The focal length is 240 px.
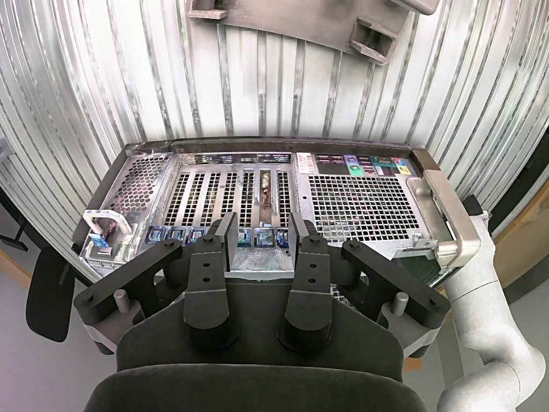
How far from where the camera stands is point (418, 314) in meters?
0.067

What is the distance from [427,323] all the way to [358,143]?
10.03 inches

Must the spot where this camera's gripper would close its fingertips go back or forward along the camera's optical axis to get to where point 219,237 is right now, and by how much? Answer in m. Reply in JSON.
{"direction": "back", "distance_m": 0.038}

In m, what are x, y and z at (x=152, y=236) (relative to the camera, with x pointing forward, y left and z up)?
(0.207, 0.114, -0.029)

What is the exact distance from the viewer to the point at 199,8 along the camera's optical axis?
0.153 m

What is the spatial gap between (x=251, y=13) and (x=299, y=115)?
132mm

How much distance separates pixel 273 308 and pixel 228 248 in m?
0.058

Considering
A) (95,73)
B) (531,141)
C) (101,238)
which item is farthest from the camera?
(531,141)

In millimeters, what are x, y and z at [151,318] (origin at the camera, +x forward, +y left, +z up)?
(62, 37, -34)

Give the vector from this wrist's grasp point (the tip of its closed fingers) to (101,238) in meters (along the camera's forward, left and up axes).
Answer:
(0.022, 0.144, -0.013)

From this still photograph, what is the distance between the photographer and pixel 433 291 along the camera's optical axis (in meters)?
0.072

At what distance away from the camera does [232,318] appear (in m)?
0.066

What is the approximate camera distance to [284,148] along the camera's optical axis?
0.284 metres

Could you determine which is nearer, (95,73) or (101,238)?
(101,238)

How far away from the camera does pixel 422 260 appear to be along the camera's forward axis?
11.59 inches

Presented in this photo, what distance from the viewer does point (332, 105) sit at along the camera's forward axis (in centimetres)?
27.4

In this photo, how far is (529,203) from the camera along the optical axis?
55.2 cm

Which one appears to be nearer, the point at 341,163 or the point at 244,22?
the point at 244,22

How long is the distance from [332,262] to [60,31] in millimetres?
376

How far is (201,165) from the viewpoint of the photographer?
302mm

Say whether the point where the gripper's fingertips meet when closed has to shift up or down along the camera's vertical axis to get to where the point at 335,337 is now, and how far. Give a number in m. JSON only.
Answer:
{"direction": "down", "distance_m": 0.021}

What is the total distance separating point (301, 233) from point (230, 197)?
23.4 centimetres

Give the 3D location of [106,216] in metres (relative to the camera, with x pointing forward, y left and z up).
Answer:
(0.183, 0.151, -0.009)

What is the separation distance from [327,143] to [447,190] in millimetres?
155

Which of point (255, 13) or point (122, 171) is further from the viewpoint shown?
point (122, 171)

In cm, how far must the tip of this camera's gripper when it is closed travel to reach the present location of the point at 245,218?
9.9

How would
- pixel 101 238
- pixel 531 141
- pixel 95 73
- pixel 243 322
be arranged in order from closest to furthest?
pixel 243 322, pixel 101 238, pixel 95 73, pixel 531 141
